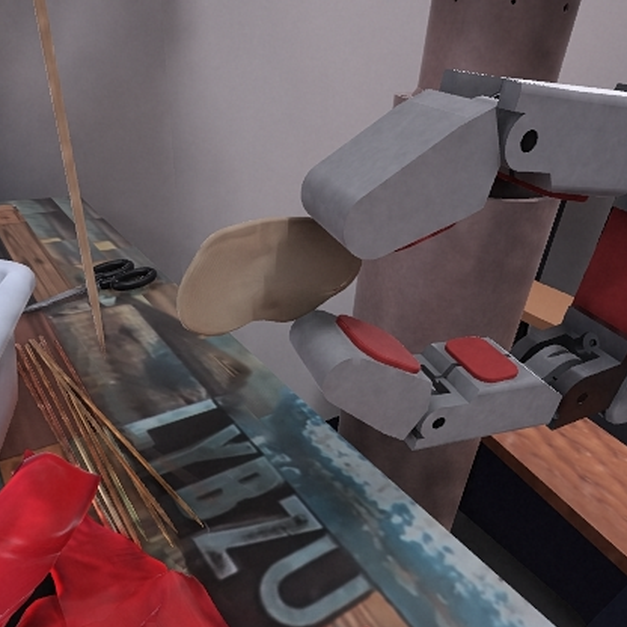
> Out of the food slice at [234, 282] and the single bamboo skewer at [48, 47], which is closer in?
I'd say the single bamboo skewer.
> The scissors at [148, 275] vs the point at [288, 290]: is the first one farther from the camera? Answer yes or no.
Yes.
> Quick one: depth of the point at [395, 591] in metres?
It's about 0.240 m away.
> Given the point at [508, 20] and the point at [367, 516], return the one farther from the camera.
The point at [508, 20] is the more distant one.
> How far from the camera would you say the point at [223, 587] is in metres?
0.236 m from the camera.
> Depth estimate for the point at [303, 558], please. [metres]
Its depth is about 0.254 m.
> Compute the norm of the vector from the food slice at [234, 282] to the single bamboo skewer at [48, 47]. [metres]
roughly 0.078 m
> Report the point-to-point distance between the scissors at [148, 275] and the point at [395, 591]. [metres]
About 0.417 m, straight-line.
